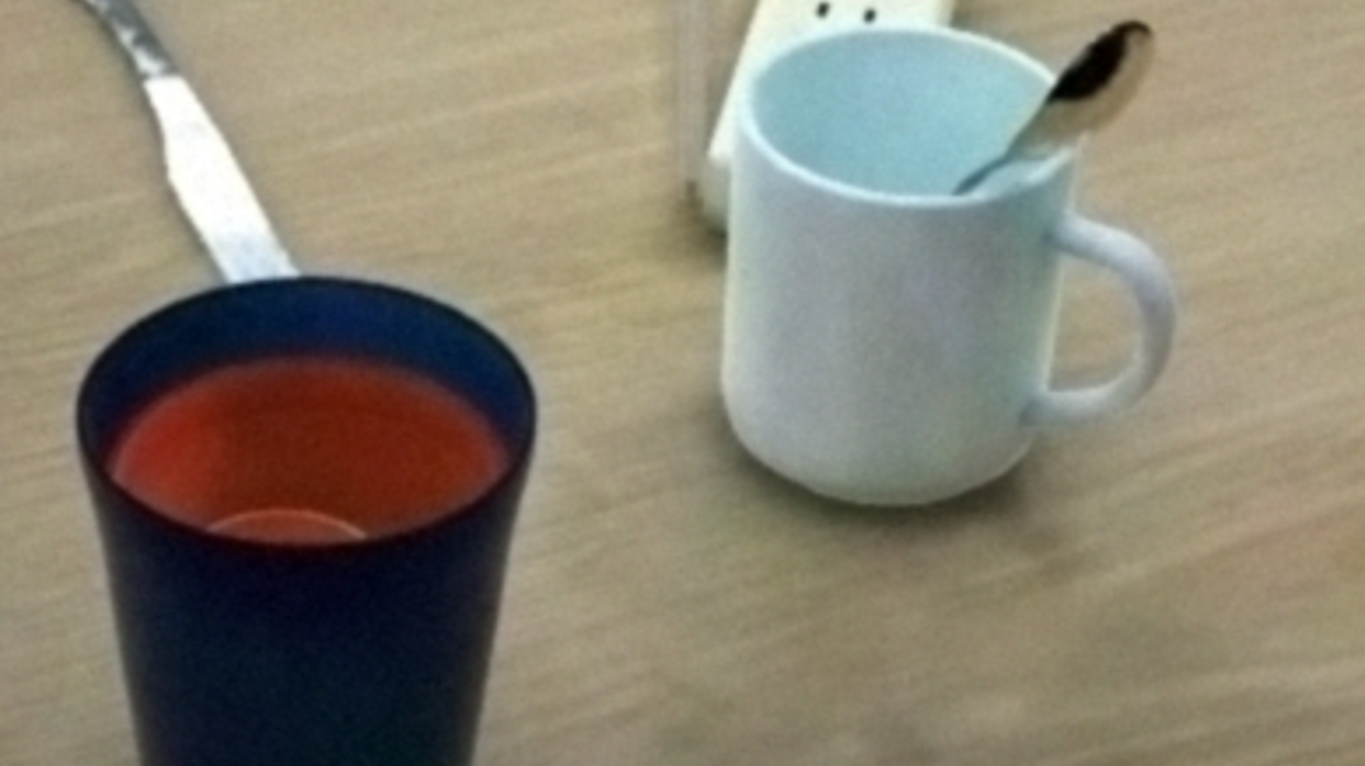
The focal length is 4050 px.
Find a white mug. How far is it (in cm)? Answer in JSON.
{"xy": [922, 379], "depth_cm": 91.1}
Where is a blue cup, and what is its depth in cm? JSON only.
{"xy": [229, 676], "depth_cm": 74.3}
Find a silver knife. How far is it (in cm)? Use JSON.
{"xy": [225, 197], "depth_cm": 102.0}
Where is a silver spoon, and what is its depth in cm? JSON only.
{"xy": [1051, 127], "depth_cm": 84.7}
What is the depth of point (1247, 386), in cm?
99.2
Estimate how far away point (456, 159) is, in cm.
104.8
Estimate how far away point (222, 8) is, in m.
1.10
